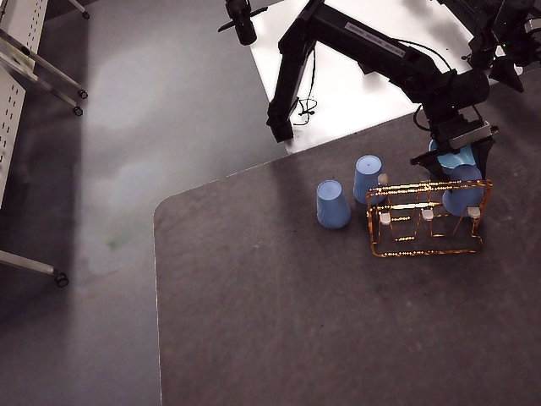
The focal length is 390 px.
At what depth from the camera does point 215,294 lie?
3.070 ft

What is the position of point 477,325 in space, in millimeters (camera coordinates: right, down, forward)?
(405, 239, 765)

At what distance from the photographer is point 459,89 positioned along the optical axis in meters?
0.695

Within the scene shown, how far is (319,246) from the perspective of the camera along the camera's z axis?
0.940m

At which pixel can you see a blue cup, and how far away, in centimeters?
[330,199], 87.7 centimeters

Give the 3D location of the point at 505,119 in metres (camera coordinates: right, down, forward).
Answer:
(0.609, -0.215, 1.011)

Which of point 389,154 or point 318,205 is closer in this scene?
point 318,205

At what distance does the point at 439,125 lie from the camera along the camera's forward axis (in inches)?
29.16

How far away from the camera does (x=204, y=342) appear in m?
0.877

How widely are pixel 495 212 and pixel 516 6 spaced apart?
1.526 feet

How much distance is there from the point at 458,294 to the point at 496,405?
0.204 metres

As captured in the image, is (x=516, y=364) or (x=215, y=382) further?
(x=215, y=382)

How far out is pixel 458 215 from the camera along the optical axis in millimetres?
854

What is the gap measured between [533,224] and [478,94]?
1.146 feet

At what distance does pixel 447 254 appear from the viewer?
0.856 metres

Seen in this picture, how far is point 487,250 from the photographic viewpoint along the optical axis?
0.840 m

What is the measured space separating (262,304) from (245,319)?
0.049m

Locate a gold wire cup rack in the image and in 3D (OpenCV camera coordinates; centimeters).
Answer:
(478, 215), at (39.2, 2.3, 73.5)

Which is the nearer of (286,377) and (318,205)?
(286,377)
